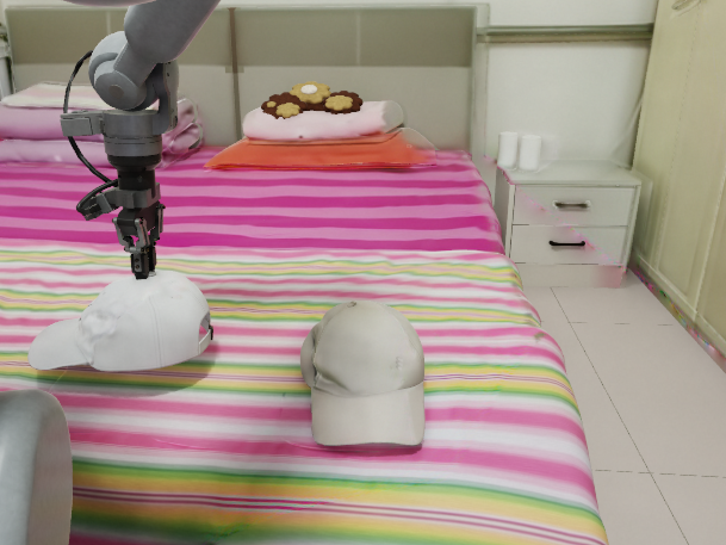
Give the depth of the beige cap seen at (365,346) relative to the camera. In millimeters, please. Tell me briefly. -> That's 827mm.
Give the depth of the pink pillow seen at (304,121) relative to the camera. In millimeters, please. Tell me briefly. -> That's 2180mm.
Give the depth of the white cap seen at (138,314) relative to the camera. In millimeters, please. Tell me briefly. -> That's 816mm.
